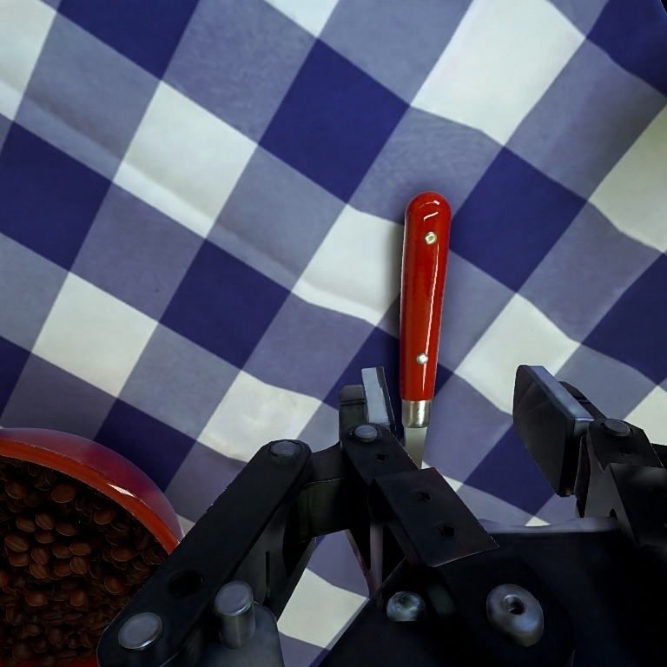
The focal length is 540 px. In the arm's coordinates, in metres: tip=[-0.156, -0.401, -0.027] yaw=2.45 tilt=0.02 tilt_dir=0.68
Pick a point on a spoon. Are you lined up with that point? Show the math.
Spoon: pixel (424, 277)
Spot straight below the gripper: (419, 329)
Error right in the picture ≈ 0.001 m
Error up in the picture ≈ 0.021 m
Picture right, in the arm's axes = (cos(yaw), sin(yaw)) = (cos(2.45), sin(2.45)) = (-0.770, 0.638)
Picture up, in the arm's axes = (-sin(yaw), cos(yaw)) = (-0.638, -0.770)
Move = error right · picture right + error up · picture up = 0.001 · (-0.770, 0.638) + 0.021 · (-0.638, -0.770) = (-0.014, -0.016) m
New position = tip + move = (-0.156, -0.401) + (-0.014, -0.016) = (-0.170, -0.417) m
Distance to move = √((-0.014)² + (-0.016)²) = 0.021 m
Lined up (within 0.02 m)? 0.021 ≥ 0.02, so no
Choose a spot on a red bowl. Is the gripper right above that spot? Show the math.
Red bowl: pixel (142, 505)
Spot straight below the gripper: (419, 329)
Error right in the picture ≈ -0.106 m
Error up in the picture ≈ -0.050 m
Picture right, in the arm's axes = (cos(yaw), sin(yaw)) = (cos(2.45), sin(2.45)) = (-0.770, 0.638)
Picture up, in the arm's axes = (-sin(yaw), cos(yaw)) = (-0.638, -0.770)
Move = error right · picture right + error up · picture up = -0.106 · (-0.770, 0.638) + (-0.050) · (-0.638, -0.770) = (0.114, -0.029) m
New position = tip + move = (-0.156, -0.401) + (0.114, -0.029) = (-0.042, -0.430) m
Distance to move = √(0.114² + (-0.029)²) = 0.118 m
Lined up (within 0.02 m)? 0.118 ≥ 0.02, so no
